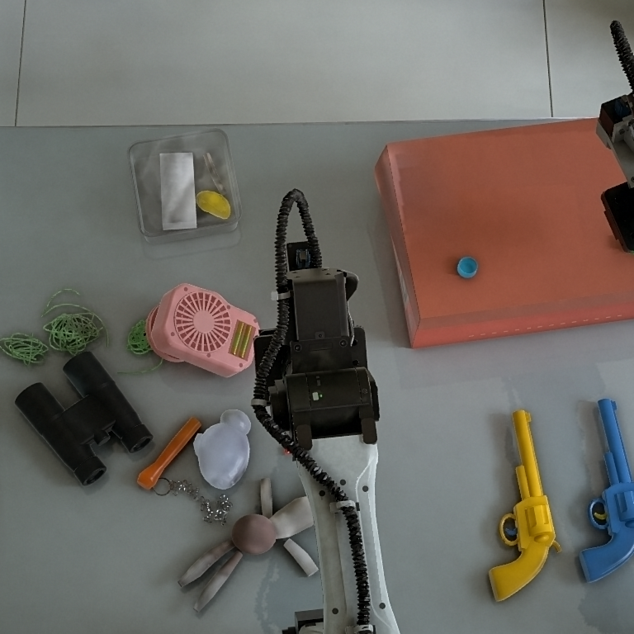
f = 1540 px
Give me the depth of the green string at (68, 316). Give it in centimeters.
Answer: about 172 centimetres
Give me the depth of the spot at pixel (619, 449). Give it in centimeters.
Answer: about 167 centimetres
Give me the depth of the rabbit doll at (260, 533). Give it in centimeters.
Answer: about 161 centimetres
Give me the depth of the black binoculars at (59, 426). Give it in centimeters.
Answer: about 165 centimetres
